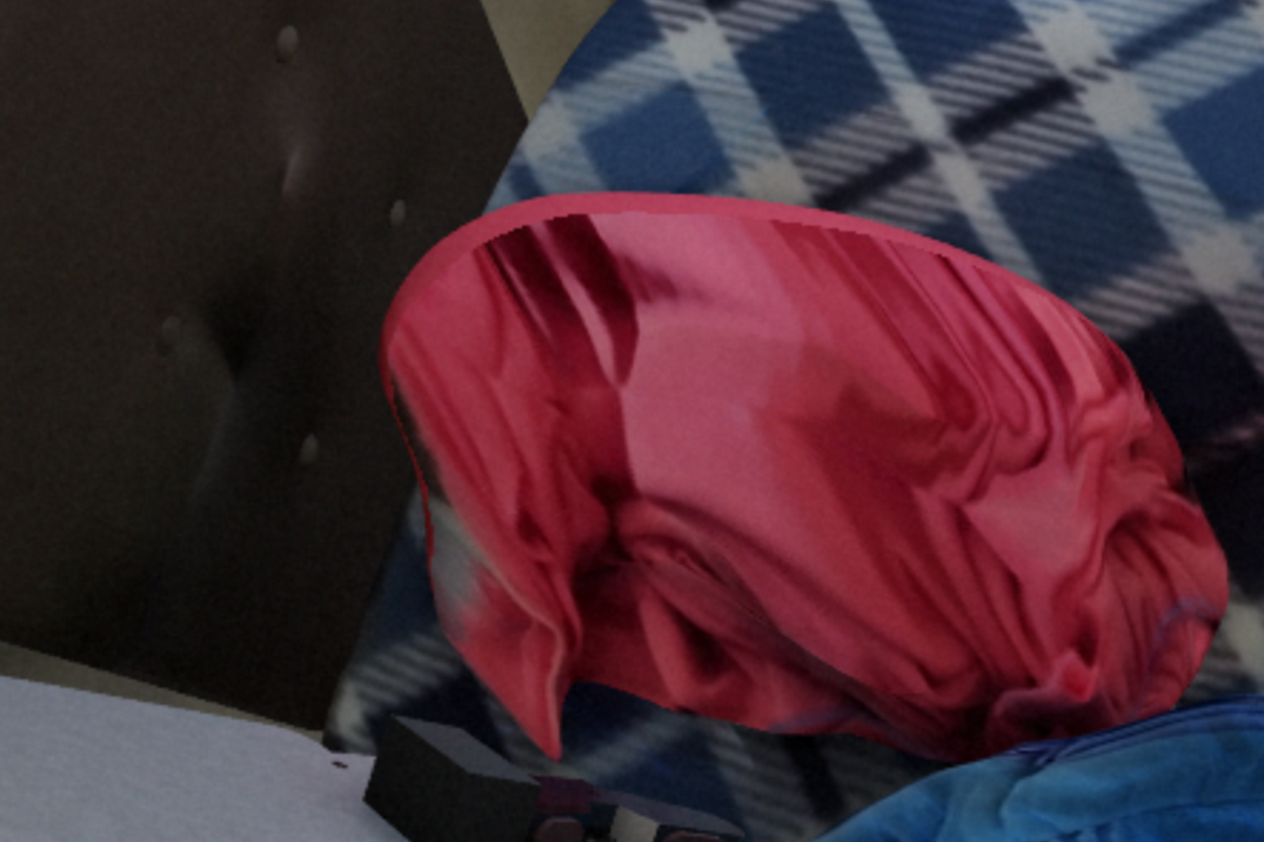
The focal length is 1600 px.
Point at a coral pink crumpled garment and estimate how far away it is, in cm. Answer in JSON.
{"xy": [871, 458], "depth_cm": 55.6}
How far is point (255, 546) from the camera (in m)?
0.83
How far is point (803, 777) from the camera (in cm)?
57.1
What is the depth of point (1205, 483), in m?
0.57
